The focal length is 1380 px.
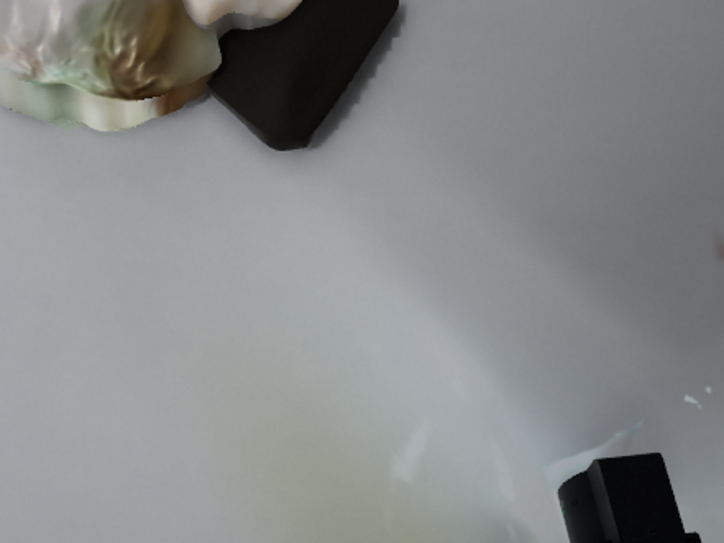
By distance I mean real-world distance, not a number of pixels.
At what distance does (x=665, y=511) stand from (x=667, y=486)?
0.014 m

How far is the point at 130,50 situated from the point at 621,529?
64.7cm

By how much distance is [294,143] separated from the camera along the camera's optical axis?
47.44 inches

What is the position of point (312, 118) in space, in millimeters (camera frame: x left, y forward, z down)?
(43, 1210, -133)

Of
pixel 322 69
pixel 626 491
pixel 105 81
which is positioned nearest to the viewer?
pixel 626 491

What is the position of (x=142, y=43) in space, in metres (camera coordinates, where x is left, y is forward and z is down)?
(0.185, 1.171, -0.192)

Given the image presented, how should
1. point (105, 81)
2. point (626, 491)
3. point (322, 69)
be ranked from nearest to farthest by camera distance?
1. point (626, 491)
2. point (105, 81)
3. point (322, 69)

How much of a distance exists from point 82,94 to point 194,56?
10.3 centimetres

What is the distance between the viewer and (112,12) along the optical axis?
118.2 cm

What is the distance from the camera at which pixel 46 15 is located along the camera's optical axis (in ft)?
3.808

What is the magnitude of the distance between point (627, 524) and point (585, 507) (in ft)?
0.115

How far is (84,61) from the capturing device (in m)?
1.156

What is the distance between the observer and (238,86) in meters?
1.227

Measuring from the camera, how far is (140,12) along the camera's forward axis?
46.96 inches

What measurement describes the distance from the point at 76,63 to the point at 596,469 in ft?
2.059

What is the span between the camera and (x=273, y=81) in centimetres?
121.7

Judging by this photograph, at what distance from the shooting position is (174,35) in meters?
1.213

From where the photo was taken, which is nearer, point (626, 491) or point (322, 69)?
point (626, 491)

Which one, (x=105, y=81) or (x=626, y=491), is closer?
(x=626, y=491)

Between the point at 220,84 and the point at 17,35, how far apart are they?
0.592 feet

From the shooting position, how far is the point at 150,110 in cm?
121.7

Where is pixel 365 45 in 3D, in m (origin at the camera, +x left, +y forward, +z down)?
(-0.003, 1.278, -0.209)
